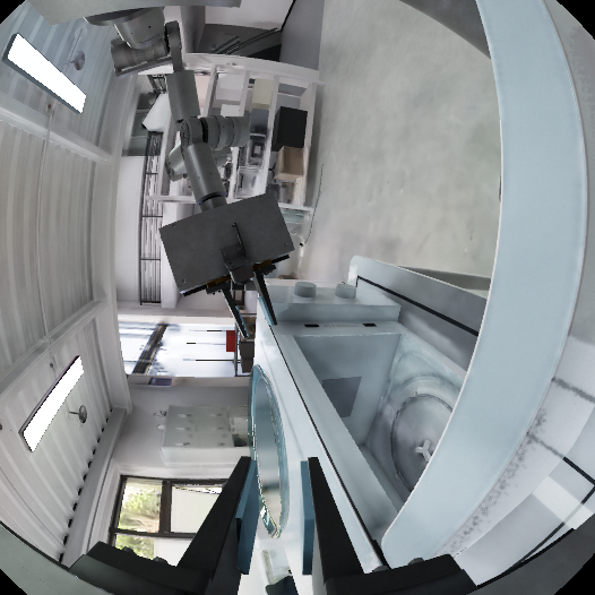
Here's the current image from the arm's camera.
[INFO] distance camera to the glass turntable at [269, 437]: 0.305 m
[INFO] pixel [363, 439] depth estimate: 0.501 m
[INFO] shallower of pixel [143, 35] and pixel [456, 198]: Pixel [143, 35]
[INFO] dist pixel [363, 439] to the glass turntable at [269, 437]: 0.286 m
[INFO] camera range to pixel [436, 507]: 0.076 m
[INFO] pixel [460, 80] distance from viewpoint: 0.976 m
